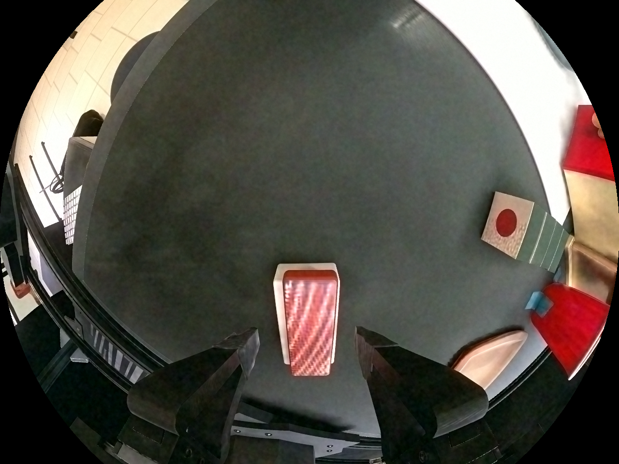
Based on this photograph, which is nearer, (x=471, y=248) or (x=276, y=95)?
(x=276, y=95)

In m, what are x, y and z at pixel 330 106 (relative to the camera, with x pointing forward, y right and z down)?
(0.096, 0.011, -0.064)

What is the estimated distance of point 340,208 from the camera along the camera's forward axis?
114 millimetres

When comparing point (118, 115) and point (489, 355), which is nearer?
point (118, 115)

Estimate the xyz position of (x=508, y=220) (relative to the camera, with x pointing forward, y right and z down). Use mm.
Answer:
(94, 126, -7)

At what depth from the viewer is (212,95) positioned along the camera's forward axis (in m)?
0.092

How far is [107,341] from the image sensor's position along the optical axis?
16.5 centimetres

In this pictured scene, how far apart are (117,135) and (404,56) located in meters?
0.191

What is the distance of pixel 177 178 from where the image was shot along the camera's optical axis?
0.106m

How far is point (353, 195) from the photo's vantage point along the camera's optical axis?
0.111 m

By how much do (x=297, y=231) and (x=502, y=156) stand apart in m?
0.154

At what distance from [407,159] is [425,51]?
74 millimetres

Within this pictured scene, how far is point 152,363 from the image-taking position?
0.504 feet

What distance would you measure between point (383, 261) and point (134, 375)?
0.363 metres

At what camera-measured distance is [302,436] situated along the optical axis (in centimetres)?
15.3

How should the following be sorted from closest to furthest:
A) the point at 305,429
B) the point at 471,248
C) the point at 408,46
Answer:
the point at 408,46
the point at 471,248
the point at 305,429

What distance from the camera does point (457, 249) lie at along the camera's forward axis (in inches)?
4.82

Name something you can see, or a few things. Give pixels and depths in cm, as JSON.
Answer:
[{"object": "light brown tray", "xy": [480, 365], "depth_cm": 17.1}, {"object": "red white block", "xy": [317, 294], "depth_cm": 9.5}]
